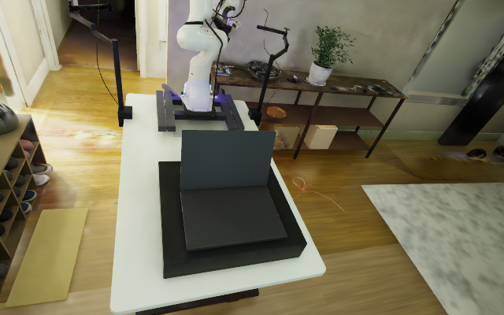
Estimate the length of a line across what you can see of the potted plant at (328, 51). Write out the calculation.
Real size: about 45.7 cm
Edge pixels: (323, 85), (333, 28)
Size in pixels = sqrt((333 - 323)^2 + (85 - 28)^2) = 58 px
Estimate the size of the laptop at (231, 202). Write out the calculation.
Real size: about 38.3 cm
Edge pixels: (224, 130), (236, 244)
Size in pixels = sqrt((236 - 224)^2 + (244 - 130)^2) = 115 px
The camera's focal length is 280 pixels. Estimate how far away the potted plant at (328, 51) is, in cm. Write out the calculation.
Depth = focal length * real size / size in pixels = 280 * 45.7 / 58 = 220.6 cm
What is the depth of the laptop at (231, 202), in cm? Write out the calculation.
Depth = focal length * real size / size in pixels = 280 * 38.3 / 115 = 93.3 cm
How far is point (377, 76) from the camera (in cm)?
277.5
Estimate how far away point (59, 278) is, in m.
1.499
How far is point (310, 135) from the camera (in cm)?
269.3
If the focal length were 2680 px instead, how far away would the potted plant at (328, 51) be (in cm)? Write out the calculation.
Depth = focal length * real size / size in pixels = 2680 * 45.7 / 58 = 2111.7 cm
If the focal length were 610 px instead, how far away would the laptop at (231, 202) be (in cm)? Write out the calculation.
Depth = focal length * real size / size in pixels = 610 * 38.3 / 115 = 203.2 cm
